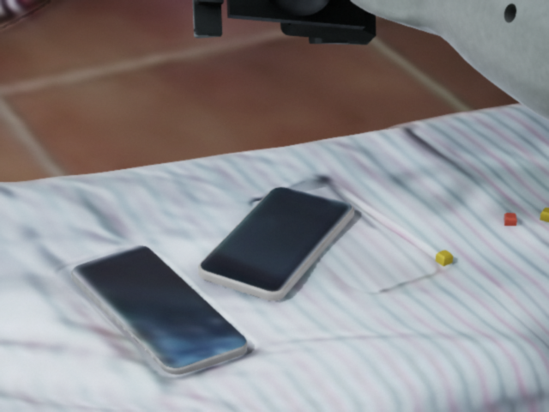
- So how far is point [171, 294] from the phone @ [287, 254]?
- 0.4 ft
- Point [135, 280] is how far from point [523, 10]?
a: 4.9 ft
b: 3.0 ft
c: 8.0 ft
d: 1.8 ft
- d
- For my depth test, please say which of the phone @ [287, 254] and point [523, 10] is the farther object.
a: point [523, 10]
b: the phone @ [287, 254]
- b
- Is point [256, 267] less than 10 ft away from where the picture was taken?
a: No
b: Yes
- b
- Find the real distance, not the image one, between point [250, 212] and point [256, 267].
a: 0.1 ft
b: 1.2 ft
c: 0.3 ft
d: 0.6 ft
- c
